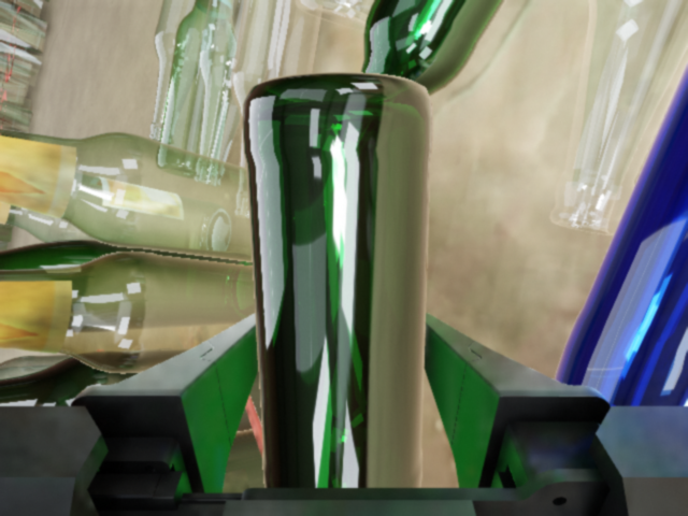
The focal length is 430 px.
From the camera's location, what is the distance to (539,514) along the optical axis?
9.8cm

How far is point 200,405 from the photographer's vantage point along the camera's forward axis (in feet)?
0.39

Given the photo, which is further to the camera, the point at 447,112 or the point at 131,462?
the point at 447,112

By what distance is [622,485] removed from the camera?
0.09 meters

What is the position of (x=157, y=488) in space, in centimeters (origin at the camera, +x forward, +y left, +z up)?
(10.7, 4.6, -5.7)

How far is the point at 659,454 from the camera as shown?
0.09 meters

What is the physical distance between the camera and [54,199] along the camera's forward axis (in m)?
0.21

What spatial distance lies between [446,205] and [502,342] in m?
0.09

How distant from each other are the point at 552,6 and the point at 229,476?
0.31 m

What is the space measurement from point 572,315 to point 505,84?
0.443 feet

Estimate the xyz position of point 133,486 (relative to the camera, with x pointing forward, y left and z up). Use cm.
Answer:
(10.7, 5.2, -5.6)

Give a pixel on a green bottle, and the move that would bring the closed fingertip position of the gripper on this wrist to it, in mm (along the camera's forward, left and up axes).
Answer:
(354,270), offset (-54, -2, 22)

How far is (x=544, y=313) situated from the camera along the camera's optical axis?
22.0 centimetres

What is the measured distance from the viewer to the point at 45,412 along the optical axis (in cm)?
10.1

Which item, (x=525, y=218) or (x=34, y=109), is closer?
(x=525, y=218)

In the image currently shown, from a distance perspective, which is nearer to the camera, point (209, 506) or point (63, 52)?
point (209, 506)

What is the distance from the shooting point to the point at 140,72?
2.405ft
